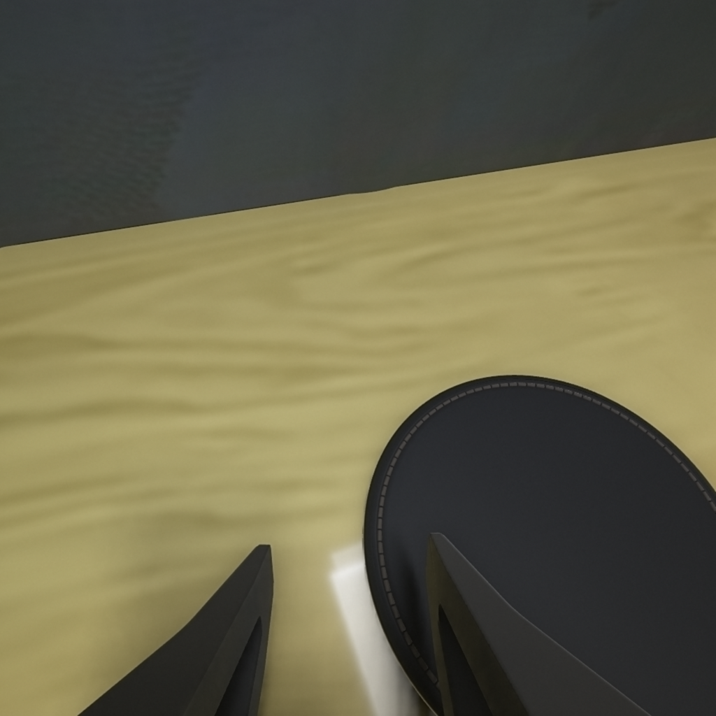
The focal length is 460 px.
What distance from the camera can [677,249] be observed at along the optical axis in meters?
0.217

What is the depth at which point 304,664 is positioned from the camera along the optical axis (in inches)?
4.64

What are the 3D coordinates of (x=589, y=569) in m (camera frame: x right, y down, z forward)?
(0.065, 0.060, 0.130)

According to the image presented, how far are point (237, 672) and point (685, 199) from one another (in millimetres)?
285

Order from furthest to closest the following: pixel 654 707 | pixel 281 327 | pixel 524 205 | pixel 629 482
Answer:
pixel 524 205, pixel 281 327, pixel 629 482, pixel 654 707

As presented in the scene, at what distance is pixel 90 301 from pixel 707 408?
0.237 m

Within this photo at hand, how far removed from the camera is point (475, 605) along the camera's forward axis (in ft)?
0.245

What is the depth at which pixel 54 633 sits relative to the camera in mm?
119

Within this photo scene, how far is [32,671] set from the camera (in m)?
0.114

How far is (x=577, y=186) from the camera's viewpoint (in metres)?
0.242

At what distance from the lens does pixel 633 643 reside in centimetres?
12.0

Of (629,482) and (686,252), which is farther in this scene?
(686,252)

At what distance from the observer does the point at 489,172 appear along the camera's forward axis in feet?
0.806

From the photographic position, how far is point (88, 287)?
186mm

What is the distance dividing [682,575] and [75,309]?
0.733ft

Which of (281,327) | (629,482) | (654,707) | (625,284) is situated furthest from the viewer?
(625,284)

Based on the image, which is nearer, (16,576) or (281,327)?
(16,576)

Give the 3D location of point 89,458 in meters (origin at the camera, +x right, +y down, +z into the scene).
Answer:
(-0.085, 0.032, 0.146)

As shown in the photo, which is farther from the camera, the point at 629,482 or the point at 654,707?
the point at 629,482

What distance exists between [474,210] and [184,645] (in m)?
0.212

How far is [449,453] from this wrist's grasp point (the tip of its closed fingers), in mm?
53

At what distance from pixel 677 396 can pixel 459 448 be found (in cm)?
8.9

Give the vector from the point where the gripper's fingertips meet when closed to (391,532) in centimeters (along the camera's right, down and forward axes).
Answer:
(1.2, 0.3, 2.4)

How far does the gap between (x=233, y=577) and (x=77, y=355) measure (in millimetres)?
118

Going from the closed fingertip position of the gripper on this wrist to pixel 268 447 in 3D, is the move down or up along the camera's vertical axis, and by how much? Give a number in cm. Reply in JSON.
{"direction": "up", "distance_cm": 1.9}

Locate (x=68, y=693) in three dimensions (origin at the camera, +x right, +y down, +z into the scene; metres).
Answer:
(-0.071, 0.082, 0.112)

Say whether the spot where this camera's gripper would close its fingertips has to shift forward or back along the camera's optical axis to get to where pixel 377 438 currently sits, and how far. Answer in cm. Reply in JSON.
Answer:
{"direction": "forward", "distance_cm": 4.5}
